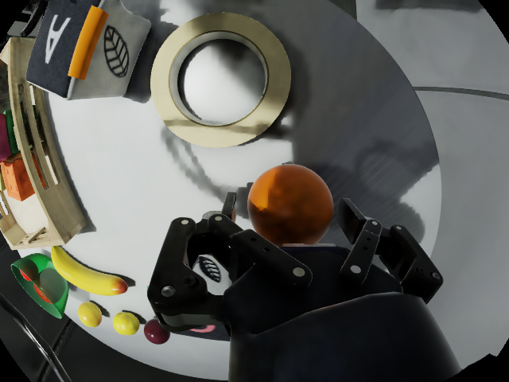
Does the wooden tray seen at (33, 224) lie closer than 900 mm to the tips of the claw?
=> Yep.
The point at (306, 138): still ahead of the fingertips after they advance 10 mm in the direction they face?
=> Yep.
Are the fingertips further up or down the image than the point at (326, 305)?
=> Up.
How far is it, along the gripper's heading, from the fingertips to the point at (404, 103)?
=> 22 mm.
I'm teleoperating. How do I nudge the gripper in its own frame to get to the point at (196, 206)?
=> 87 mm left, 20 mm down and 22 mm forward.
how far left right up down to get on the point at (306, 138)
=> 19 mm right and 48 mm up.
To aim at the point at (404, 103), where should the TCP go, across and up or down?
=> 127 mm right and 95 mm up.
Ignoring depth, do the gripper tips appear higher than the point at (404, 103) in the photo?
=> Nope.
